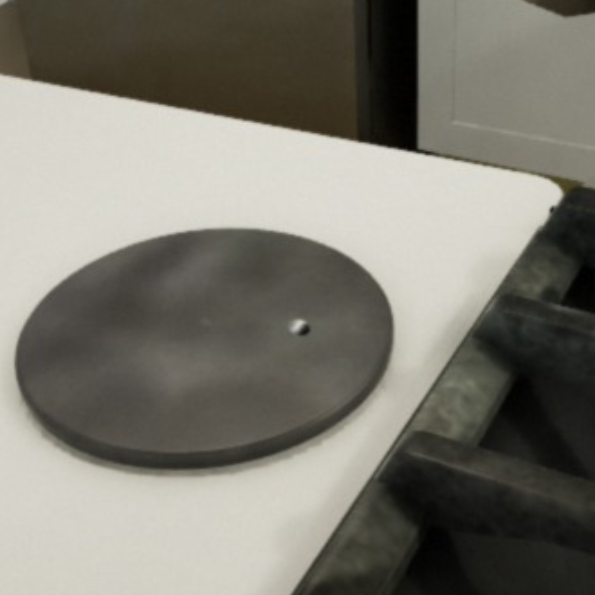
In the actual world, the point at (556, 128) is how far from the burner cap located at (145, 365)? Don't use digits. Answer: One hundred seventy-three centimetres.
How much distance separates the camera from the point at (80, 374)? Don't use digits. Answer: Thirty-one centimetres.
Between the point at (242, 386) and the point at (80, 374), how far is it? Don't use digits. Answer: Five centimetres.
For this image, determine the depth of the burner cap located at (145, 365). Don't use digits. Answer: Thirty-one centimetres.
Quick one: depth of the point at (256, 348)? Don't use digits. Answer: Thirty-one centimetres.
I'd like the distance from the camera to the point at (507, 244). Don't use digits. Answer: Thirty-six centimetres.
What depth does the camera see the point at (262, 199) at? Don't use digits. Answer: Thirty-nine centimetres.
